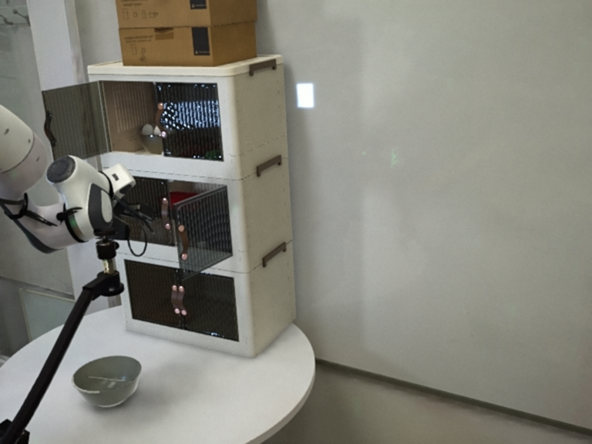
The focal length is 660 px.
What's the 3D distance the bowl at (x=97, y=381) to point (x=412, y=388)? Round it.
3 feet
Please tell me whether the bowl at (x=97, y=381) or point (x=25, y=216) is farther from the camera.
the bowl at (x=97, y=381)
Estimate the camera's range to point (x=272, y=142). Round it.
6 feet
